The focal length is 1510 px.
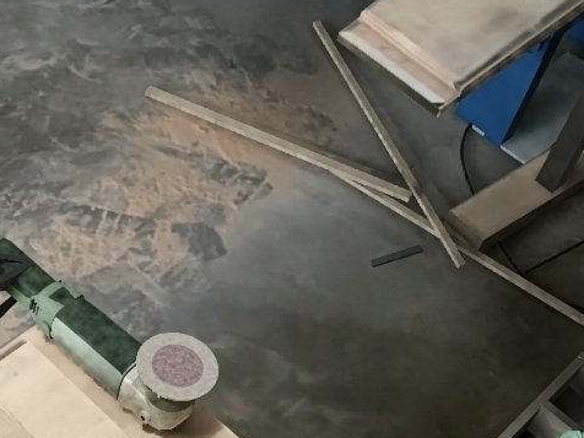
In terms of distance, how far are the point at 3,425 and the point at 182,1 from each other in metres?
2.23

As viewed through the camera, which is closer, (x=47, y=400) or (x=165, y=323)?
(x=47, y=400)

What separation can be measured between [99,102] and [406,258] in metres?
0.79

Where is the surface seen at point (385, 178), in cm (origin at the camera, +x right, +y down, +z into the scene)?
(21.3, -9.2, 352.8)

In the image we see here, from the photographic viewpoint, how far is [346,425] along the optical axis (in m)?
3.08

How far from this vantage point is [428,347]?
10.658ft

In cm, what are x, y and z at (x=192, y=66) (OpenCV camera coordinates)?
(-23.9, -36.2, 362.4)

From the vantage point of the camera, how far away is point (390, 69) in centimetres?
249.4

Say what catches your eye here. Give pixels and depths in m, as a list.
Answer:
- green sander [156,394]: 1.793 m

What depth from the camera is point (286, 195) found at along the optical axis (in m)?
3.43

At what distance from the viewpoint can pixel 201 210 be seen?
3354 millimetres

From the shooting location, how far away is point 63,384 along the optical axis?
185.3cm

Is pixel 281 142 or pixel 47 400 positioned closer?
pixel 47 400

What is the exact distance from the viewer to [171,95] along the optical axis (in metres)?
3.53

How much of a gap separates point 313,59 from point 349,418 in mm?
1016

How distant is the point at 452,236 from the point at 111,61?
2.937 feet

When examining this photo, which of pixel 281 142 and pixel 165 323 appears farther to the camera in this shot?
pixel 281 142

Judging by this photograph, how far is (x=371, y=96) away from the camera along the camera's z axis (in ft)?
12.09
